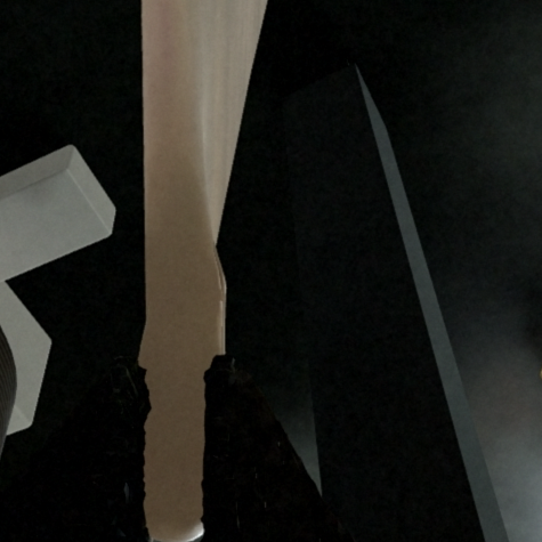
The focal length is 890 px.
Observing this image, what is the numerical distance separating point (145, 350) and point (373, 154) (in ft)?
1.002

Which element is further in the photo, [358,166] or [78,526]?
[358,166]

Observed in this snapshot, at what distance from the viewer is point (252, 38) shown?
0.217 metres

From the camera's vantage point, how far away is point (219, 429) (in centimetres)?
7.9

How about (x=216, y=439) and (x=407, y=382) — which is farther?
(x=407, y=382)

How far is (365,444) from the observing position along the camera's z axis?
266 mm

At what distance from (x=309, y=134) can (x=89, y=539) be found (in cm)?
37.9

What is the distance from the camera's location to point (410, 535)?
0.236 meters

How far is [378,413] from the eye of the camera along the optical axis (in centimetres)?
27.3

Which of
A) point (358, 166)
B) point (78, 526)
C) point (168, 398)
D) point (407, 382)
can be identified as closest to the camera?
point (78, 526)

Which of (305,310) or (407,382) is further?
(305,310)

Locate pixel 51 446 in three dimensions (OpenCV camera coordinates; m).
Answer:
(-0.018, 0.015, 0.073)

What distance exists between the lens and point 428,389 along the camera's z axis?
27.1cm

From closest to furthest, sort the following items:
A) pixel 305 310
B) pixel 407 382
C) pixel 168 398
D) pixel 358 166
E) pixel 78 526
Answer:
pixel 78 526
pixel 168 398
pixel 407 382
pixel 305 310
pixel 358 166

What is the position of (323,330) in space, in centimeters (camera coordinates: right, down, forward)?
(1.8, 2.1, 31.5)

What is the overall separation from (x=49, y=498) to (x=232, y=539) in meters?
0.014

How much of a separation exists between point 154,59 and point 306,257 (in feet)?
0.872

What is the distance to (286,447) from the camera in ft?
0.249

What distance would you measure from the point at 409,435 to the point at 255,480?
0.199 meters

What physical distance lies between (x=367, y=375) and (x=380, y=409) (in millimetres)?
16

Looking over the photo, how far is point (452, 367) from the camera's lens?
1.034 ft

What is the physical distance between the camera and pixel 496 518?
0.866 ft

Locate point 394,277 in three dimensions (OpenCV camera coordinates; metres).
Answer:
(0.043, 0.002, 0.319)
